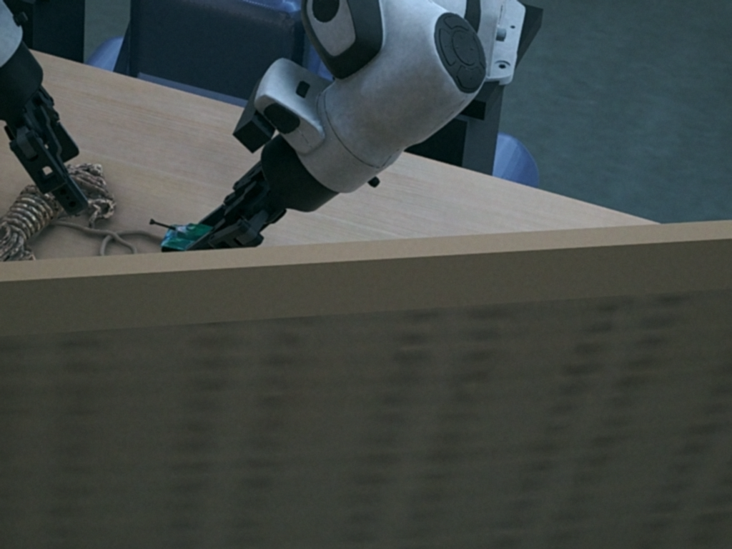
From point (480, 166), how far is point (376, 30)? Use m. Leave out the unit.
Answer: 0.70
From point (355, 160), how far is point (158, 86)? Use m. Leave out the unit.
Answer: 0.57
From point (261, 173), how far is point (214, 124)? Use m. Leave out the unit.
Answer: 0.39
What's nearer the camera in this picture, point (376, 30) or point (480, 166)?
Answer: point (376, 30)
